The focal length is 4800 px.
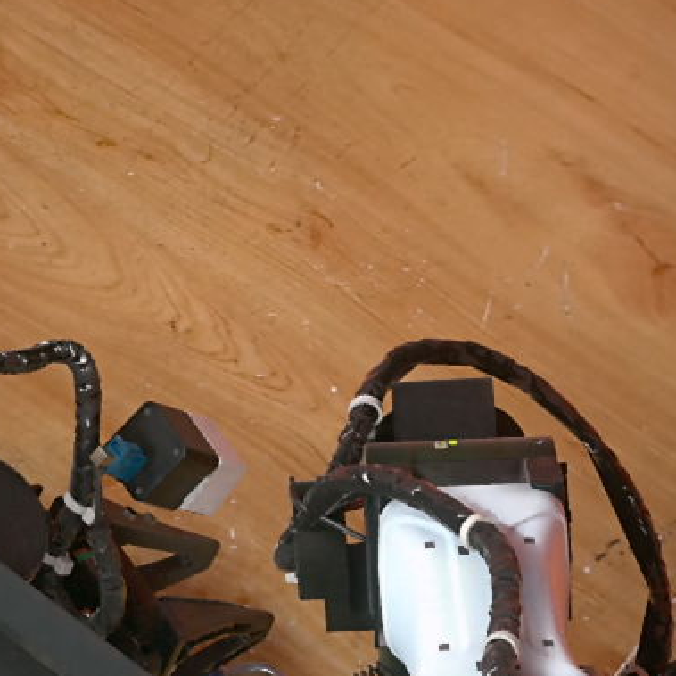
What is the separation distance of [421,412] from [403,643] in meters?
0.161

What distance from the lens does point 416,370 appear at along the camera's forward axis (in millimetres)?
2143

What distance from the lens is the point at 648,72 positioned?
89.33 inches

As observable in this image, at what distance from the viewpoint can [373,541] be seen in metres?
1.632

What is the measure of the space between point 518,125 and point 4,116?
0.790 feet

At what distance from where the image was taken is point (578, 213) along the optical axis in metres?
2.207

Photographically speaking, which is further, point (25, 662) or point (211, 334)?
point (211, 334)

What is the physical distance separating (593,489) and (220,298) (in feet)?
0.657

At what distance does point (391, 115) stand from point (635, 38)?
127 millimetres

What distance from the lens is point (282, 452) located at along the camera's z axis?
2110 mm

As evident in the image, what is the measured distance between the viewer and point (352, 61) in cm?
227.4

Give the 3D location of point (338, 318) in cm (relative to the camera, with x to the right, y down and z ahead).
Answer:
(0.0, -0.9, 216.4)

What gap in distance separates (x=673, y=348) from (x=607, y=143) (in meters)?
0.131

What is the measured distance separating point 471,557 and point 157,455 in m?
0.312

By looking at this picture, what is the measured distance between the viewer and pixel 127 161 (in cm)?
223.0

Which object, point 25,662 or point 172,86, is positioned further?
point 172,86

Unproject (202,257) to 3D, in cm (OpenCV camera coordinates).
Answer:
(-6.2, -3.7, 218.9)

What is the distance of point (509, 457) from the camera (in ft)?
5.423

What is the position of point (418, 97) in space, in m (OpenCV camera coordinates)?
(0.038, -0.113, 2.258)

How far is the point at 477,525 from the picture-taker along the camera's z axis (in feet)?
5.138
